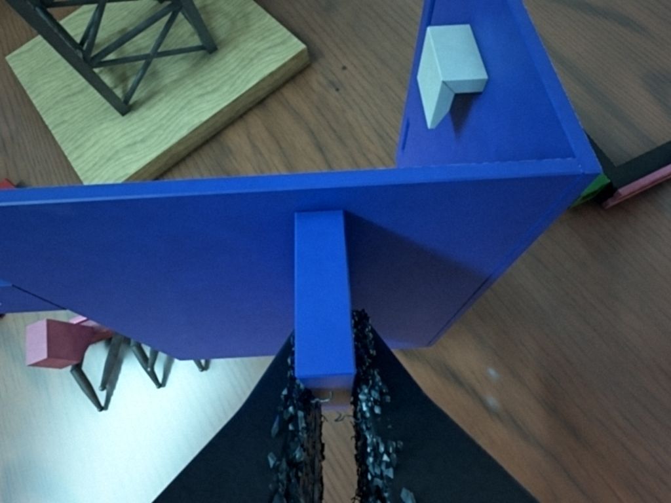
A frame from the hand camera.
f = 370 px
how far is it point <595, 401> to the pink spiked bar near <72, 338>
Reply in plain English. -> Best guess: 28.8 centimetres.
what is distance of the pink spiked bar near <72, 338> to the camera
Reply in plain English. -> It's roughly 21.0 centimetres from the lens.
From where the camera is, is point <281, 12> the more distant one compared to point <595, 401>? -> yes
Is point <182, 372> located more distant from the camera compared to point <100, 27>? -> no
